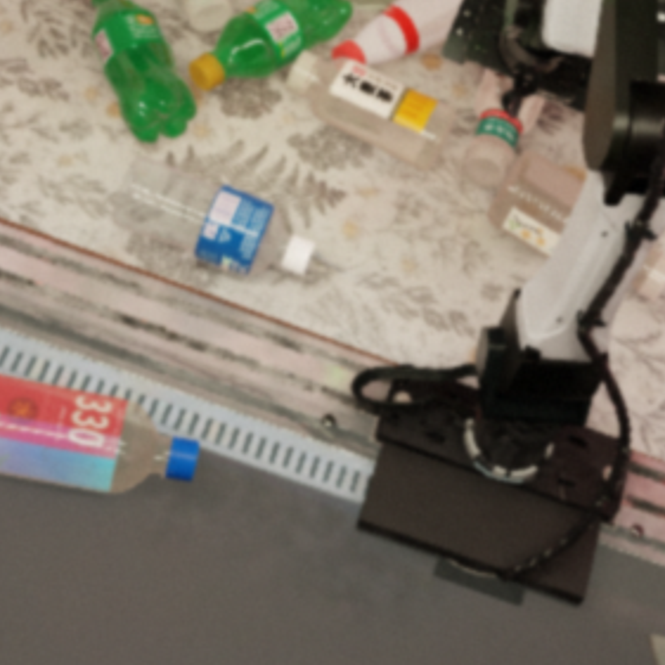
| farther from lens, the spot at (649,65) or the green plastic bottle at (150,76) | The green plastic bottle at (150,76) |
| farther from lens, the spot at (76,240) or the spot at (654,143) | The spot at (76,240) |
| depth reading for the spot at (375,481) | 136 centimetres |
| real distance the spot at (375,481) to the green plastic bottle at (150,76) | 39 centimetres |
